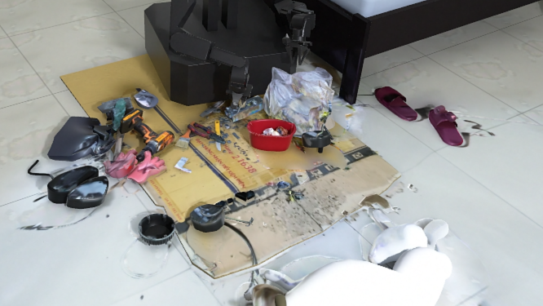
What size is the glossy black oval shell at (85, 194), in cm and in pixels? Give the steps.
True span ~ 15.9 cm
Edges: (66, 201), (108, 187)
Apparent span = sqrt((108 - 66)**2 + (201 - 187)**2) = 44 px
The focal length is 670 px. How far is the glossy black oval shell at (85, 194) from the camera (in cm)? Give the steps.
Depth = focal length * true span / apparent span = 670 * 15.9 / 44 = 242.1 cm
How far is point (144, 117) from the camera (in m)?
2.927
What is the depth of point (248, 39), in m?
3.036
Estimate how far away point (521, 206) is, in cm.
258.3
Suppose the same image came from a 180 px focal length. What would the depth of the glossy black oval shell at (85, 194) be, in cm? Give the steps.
Depth = focal length * true span / apparent span = 180 * 15.9 / 44 = 65.0 cm
